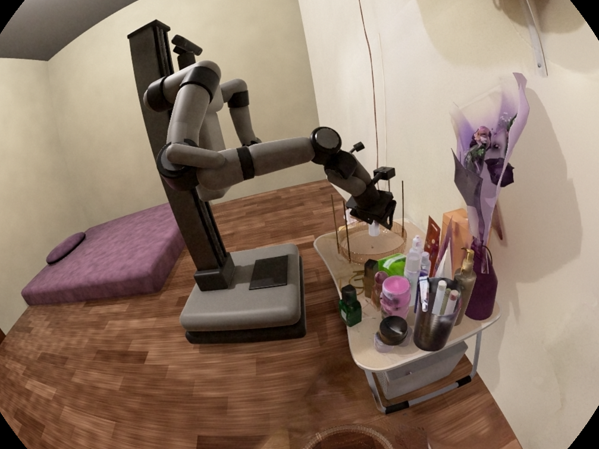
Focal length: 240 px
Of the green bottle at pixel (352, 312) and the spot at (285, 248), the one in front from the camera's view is the green bottle at pixel (352, 312).
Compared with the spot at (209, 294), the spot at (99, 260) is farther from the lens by 20.6 in.
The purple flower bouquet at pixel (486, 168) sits 16.7 in from the camera.
